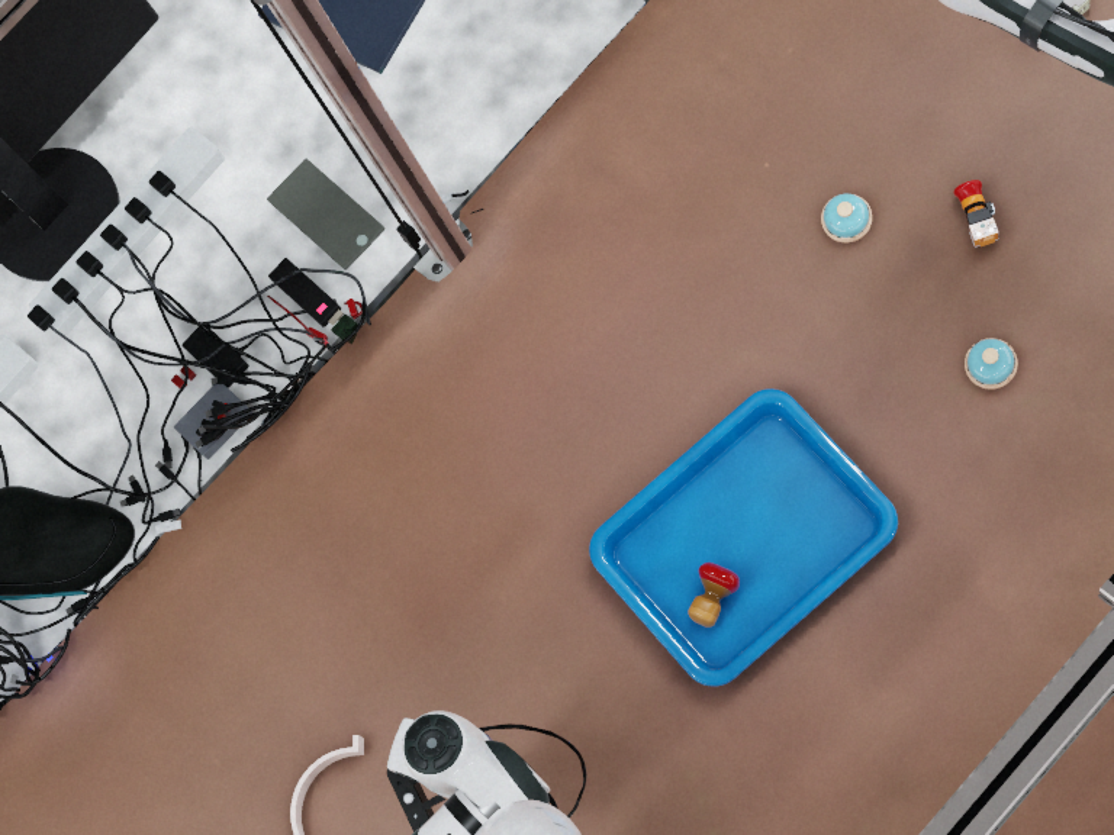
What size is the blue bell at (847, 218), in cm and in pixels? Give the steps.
True span ≈ 6.6 cm
Edge pixels: (820, 218), (871, 218)
Apparent span = 871 − 820 = 51 px
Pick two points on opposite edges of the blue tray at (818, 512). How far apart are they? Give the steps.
True span ≈ 33.7 cm
Edge pixels: (643, 623), (842, 449)
Apparent span = √((842 − 643)² + (623 − 449)²) = 264 px
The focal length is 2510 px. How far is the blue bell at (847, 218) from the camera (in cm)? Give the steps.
Distance = focal length × true span ÷ apparent span = 2510 × 6.6 ÷ 51 = 324.8 cm
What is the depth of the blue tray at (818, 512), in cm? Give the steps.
Distance = focal length × true span ÷ apparent span = 2510 × 33.7 ÷ 264 = 320.4 cm
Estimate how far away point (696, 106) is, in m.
3.420
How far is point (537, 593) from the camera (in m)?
3.265
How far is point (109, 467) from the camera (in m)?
3.435
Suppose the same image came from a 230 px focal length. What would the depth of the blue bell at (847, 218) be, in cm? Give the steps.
Distance = focal length × true span ÷ apparent span = 230 × 6.6 ÷ 51 = 29.8 cm
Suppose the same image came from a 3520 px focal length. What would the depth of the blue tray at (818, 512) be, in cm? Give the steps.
Distance = focal length × true span ÷ apparent span = 3520 × 33.7 ÷ 264 = 449.3 cm
